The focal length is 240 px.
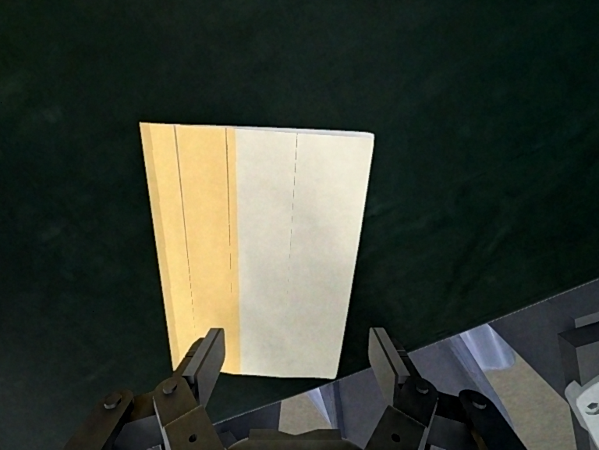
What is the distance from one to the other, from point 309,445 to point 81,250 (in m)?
0.221

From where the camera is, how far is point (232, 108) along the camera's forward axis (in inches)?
6.29

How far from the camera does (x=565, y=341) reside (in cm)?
20.3

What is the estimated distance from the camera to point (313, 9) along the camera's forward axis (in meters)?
0.142

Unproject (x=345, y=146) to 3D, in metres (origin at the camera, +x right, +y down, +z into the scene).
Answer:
(0.030, -0.051, 0.157)

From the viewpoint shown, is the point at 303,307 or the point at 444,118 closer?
the point at 444,118

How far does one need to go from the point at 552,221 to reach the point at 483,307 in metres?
0.082

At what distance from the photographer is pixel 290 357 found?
21.7 centimetres

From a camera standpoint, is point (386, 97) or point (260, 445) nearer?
point (260, 445)

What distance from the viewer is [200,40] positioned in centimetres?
14.8

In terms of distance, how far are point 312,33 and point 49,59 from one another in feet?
0.550

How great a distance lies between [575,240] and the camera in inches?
7.12

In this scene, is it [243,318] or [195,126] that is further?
[243,318]

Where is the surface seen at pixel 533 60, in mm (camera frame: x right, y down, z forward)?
(142, -99, 146)

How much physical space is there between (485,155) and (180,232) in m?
0.222

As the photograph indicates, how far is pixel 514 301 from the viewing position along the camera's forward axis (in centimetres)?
19.9

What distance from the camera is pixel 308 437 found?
0.263 feet
